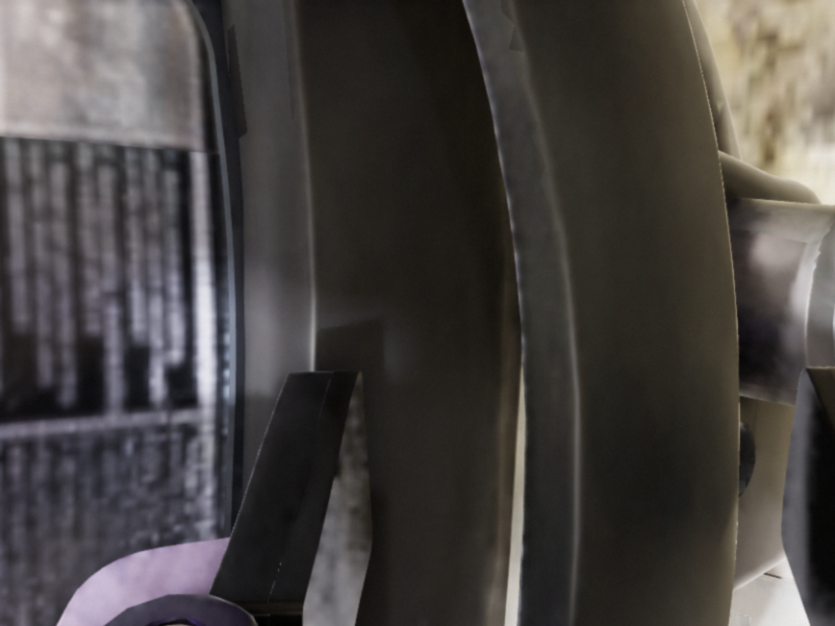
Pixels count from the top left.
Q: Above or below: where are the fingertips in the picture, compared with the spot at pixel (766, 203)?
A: below
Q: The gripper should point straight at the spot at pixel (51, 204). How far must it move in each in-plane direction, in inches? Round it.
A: left: 2; up: 1
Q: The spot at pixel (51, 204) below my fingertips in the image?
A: no
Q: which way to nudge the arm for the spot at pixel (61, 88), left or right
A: left
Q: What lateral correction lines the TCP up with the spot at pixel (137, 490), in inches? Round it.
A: left: 2
